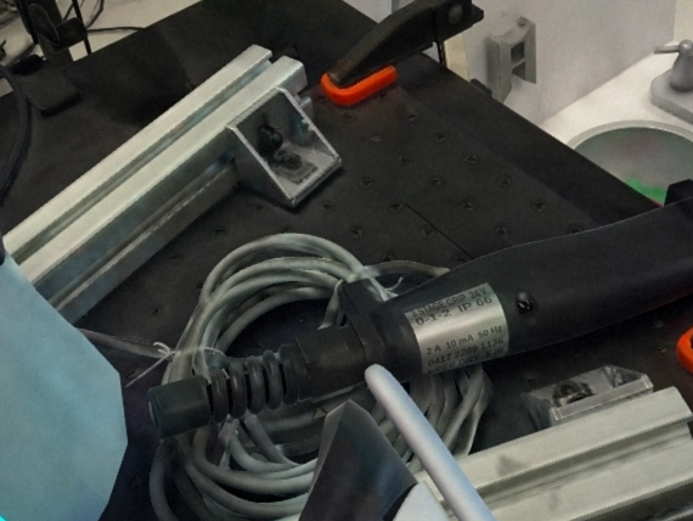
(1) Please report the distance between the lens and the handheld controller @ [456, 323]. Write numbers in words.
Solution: four hundred twelve millimetres
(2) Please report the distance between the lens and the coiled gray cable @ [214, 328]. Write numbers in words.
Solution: four hundred sixty-seven millimetres
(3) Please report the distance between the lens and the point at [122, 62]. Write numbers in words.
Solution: six hundred seventy-one millimetres
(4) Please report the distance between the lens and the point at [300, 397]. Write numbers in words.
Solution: four hundred three millimetres
